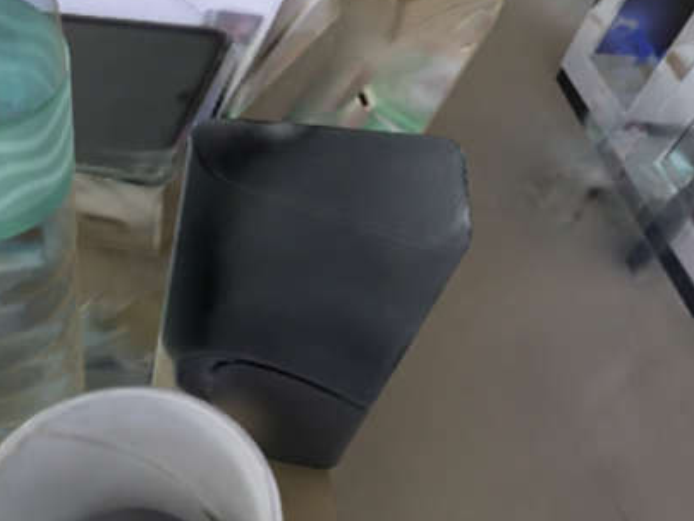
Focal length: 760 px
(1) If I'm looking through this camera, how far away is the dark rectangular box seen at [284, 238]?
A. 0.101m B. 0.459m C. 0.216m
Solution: C
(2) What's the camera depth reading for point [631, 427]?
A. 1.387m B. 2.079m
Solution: A
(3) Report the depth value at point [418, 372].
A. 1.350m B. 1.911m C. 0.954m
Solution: A
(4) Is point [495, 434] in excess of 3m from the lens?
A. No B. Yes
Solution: A
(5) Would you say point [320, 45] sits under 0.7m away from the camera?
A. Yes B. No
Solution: A
